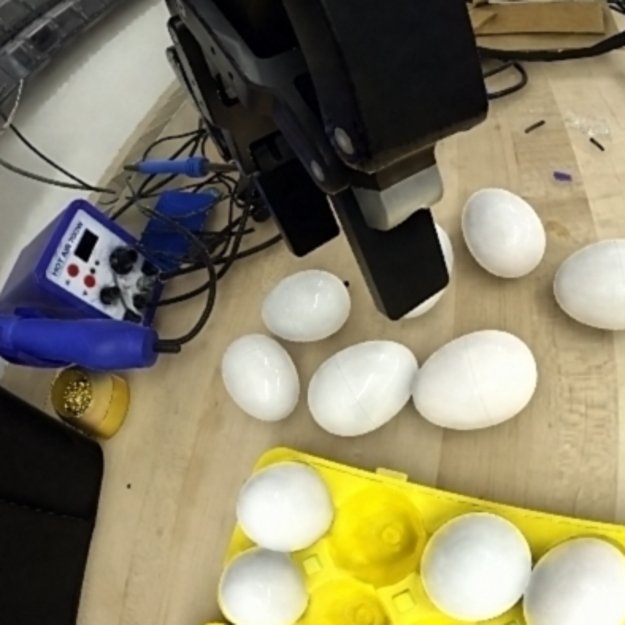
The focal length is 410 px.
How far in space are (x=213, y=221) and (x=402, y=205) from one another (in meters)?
0.391

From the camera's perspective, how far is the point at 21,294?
1.029 ft

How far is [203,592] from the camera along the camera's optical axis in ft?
0.714

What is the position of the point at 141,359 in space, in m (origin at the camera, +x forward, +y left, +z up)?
(0.283, 0.128, -0.033)

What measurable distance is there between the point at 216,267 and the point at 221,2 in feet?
1.056

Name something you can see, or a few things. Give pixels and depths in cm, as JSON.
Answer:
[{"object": "blue hot air gun", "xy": [127, 351], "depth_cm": 28.1}, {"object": "loose white egg", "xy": [368, 367], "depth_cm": 19.3}]

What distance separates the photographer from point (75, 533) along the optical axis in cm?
28.3

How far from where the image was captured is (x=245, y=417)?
27.4cm

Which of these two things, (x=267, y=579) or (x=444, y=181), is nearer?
(x=267, y=579)

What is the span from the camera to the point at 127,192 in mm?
476

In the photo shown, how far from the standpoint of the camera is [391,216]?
0.079 m

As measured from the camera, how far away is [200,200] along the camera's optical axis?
42.6 centimetres

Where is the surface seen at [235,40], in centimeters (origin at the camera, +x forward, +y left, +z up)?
(7.4, 1.7, 5.9)

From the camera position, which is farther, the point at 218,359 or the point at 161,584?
the point at 218,359

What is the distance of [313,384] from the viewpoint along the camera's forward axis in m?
0.206

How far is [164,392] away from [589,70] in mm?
496

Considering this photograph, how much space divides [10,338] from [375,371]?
0.317 meters

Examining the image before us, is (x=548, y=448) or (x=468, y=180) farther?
(x=468, y=180)
